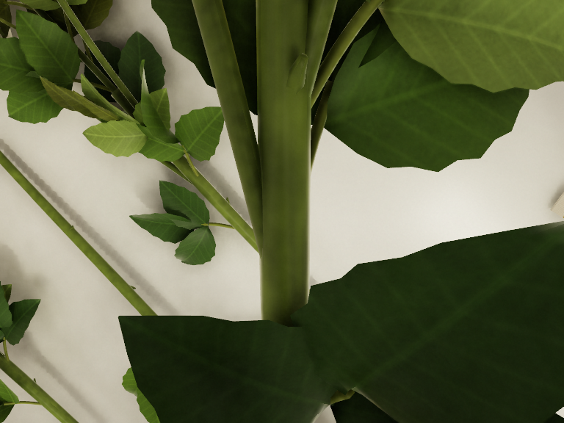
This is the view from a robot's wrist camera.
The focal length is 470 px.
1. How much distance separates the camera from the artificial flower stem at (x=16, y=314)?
282 mm
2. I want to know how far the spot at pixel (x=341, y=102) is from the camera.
65 mm
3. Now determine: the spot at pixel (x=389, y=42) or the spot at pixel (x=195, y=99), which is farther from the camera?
The spot at pixel (x=195, y=99)
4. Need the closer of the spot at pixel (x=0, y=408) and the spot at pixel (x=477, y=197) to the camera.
The spot at pixel (x=477, y=197)
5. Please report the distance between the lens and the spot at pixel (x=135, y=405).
309 mm
